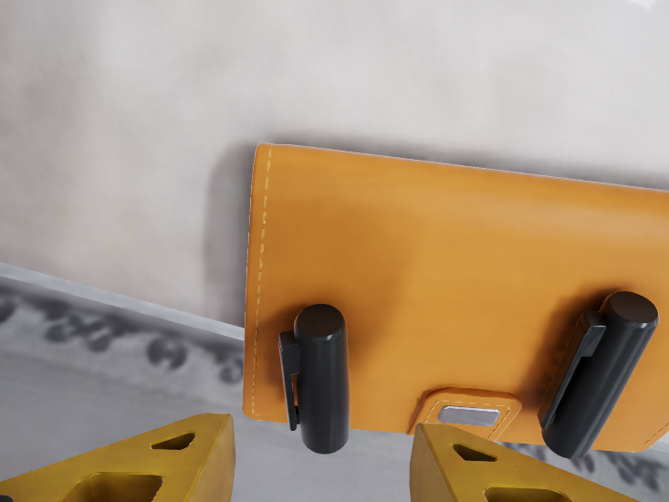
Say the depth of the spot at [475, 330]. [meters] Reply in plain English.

Measured from the camera, the spot at [475, 330] is 0.111 meters away.

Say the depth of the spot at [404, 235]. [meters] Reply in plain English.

Measured from the camera, the spot at [404, 235] is 0.098 meters away.

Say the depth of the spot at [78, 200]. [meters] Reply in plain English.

Measured from the camera, the spot at [78, 200] is 0.111 meters away.

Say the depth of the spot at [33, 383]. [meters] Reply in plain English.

Measured from the camera, the spot at [33, 383] is 0.173 meters away.

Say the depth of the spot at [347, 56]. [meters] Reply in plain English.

Measured from the camera, the spot at [347, 56] is 0.092 meters away.

